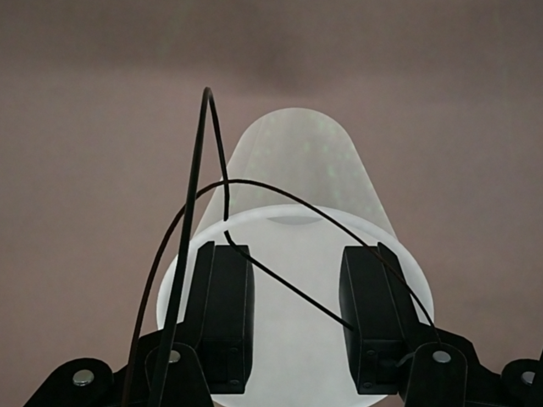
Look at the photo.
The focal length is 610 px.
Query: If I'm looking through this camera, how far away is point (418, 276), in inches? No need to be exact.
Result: The estimated depth of point (418, 276) from the camera is 6 inches.
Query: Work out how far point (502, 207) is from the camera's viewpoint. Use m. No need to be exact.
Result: The depth of point (502, 207) is 0.37 meters.
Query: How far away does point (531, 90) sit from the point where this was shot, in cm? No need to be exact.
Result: Point (531, 90) lies at roughly 34 centimeters from the camera.
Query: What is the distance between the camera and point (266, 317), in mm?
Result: The range from the camera to point (266, 317) is 226 millimeters.
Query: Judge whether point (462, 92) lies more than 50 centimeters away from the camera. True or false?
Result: false
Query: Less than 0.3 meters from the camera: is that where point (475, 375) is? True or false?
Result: true
